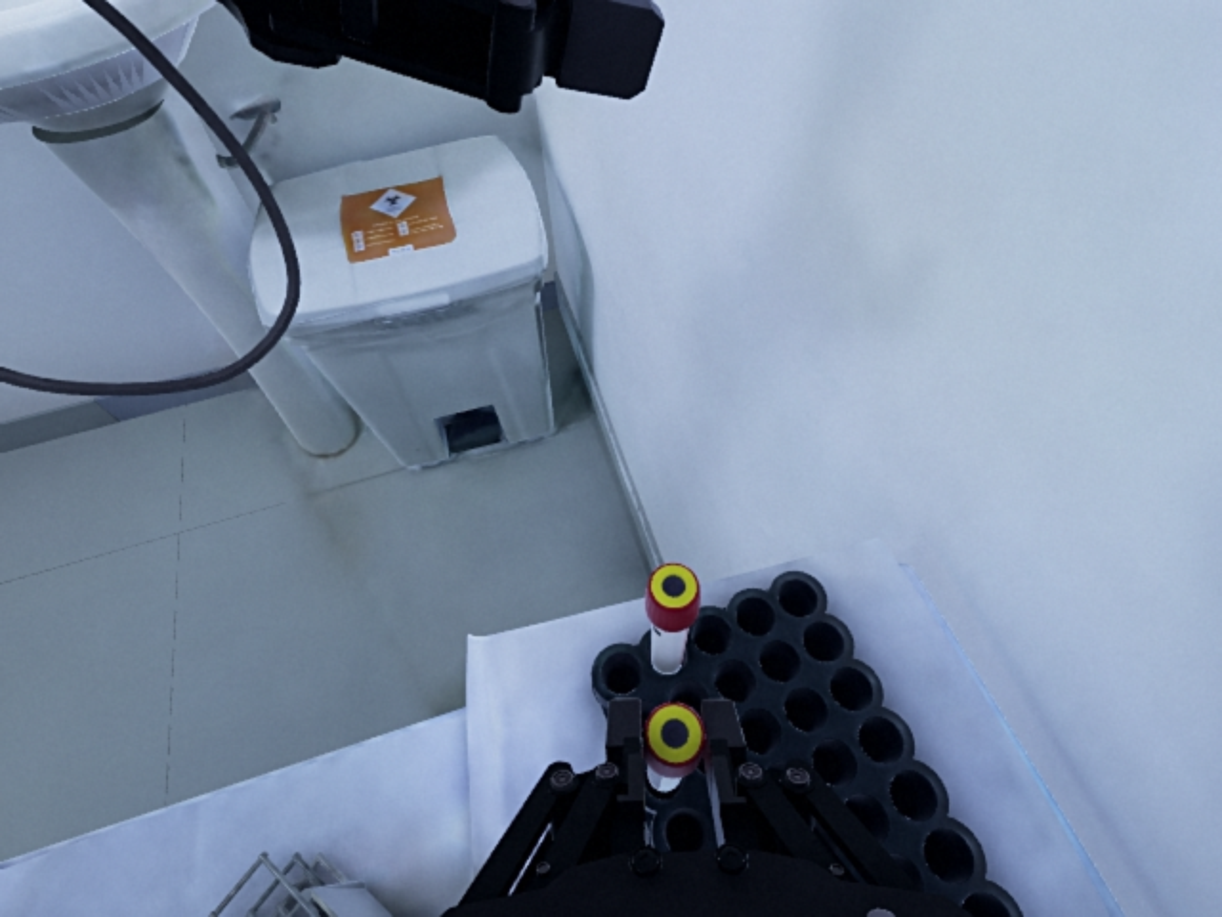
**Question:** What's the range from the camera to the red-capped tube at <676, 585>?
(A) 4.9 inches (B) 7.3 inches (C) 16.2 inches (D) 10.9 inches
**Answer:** B

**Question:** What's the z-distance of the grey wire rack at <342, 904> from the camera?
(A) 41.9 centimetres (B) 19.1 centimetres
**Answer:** B

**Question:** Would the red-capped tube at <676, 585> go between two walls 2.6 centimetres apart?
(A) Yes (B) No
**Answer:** A

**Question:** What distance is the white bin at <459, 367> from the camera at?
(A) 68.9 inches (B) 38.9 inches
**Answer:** B

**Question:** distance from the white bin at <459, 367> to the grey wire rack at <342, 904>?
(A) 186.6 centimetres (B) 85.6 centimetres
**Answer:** B

